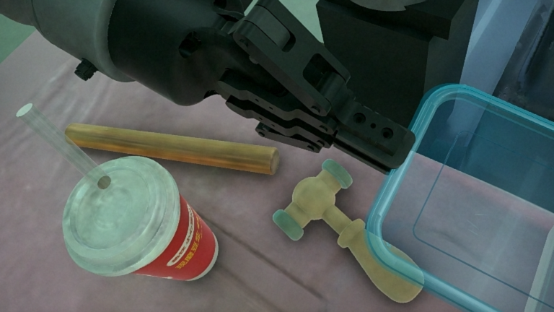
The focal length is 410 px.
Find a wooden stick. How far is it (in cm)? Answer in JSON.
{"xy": [208, 154], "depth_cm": 39.2}
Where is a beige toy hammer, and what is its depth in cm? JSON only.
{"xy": [306, 204], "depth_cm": 33.5}
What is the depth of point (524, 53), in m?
0.499
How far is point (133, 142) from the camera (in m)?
0.420
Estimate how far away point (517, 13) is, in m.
0.817
